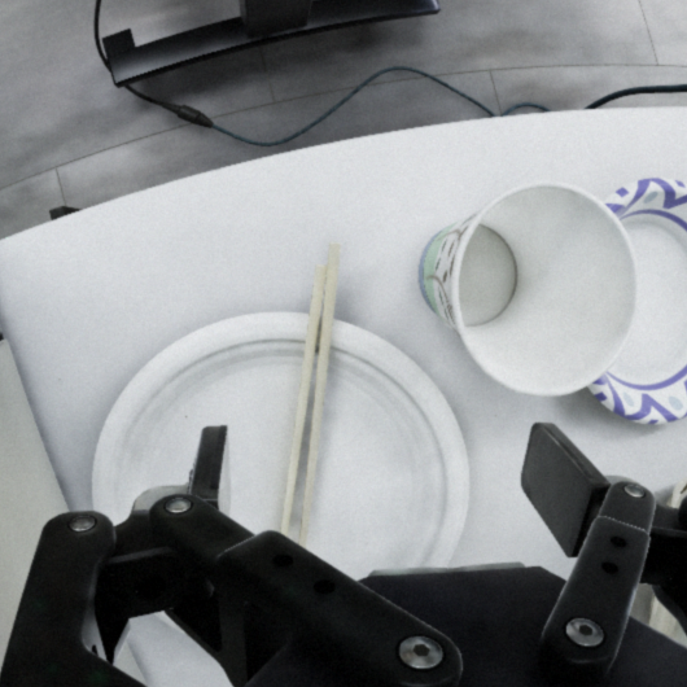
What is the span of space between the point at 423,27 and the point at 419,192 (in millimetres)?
996

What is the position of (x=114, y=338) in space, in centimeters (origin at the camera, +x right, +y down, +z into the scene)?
(-13.1, -0.5, 32.4)

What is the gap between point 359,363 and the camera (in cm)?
32.8

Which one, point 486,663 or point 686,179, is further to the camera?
point 686,179

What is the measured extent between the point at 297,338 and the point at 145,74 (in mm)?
888

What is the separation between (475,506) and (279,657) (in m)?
0.316

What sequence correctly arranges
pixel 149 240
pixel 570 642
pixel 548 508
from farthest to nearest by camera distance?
pixel 149 240
pixel 548 508
pixel 570 642

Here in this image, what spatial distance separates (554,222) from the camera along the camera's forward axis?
27.4cm

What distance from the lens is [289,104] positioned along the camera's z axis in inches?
44.35

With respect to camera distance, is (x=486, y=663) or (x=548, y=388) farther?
(x=548, y=388)

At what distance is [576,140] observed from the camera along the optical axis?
34.1 centimetres

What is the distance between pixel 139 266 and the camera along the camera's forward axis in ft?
1.050

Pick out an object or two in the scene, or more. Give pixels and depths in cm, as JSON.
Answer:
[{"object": "patterned paper cup", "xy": [503, 276], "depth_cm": 34.1}, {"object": "wooden chopsticks", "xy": [311, 469], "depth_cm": 33.4}]

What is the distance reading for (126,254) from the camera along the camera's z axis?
0.318 metres

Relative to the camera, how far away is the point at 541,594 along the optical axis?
0.091 m

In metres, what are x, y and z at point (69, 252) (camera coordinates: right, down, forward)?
(-0.154, -0.057, 0.313)

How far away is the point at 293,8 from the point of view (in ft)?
2.916

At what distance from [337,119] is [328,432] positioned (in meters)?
0.942
